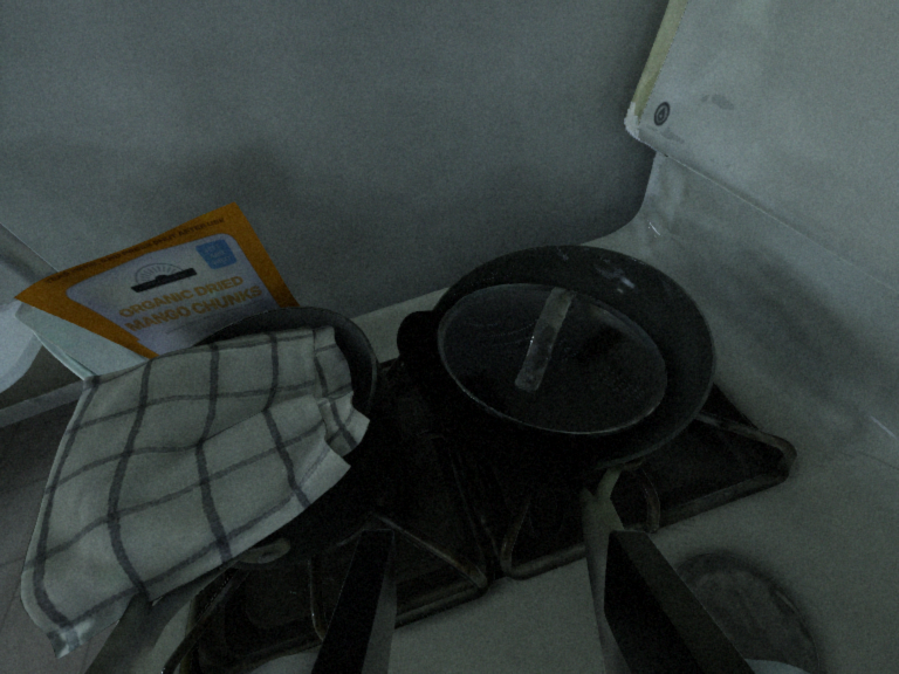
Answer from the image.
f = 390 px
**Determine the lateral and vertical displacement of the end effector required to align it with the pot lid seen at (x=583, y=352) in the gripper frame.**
84 millimetres to the right, then 2 millimetres up

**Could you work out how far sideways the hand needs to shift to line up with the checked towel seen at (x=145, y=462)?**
175 millimetres to the left

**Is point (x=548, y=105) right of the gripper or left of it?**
right

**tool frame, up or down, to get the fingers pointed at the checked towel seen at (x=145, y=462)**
down

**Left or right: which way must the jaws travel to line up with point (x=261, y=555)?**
left

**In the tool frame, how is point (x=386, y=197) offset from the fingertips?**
74 millimetres to the left, then 130 millimetres up, then 331 millimetres forward

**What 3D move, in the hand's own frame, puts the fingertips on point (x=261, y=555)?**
108 millimetres to the left, then 83 millimetres down, then 102 millimetres forward

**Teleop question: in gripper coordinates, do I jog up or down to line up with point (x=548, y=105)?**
up

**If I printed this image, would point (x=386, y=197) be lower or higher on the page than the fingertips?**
higher

